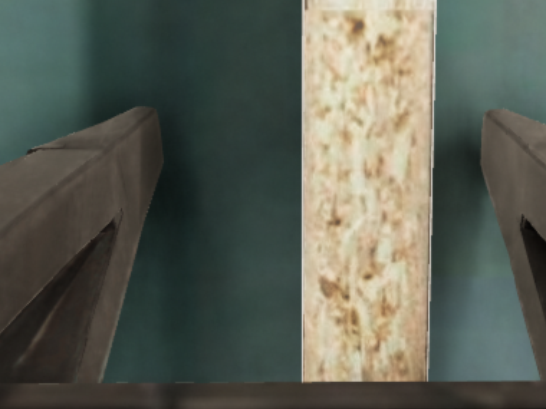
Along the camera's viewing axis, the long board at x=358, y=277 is 12.1 cm out.
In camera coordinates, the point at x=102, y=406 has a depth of 9.1 cm.
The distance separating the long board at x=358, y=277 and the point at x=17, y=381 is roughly 4.9 cm.
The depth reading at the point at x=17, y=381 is 13.2 cm.
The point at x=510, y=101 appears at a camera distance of 16.8 cm.
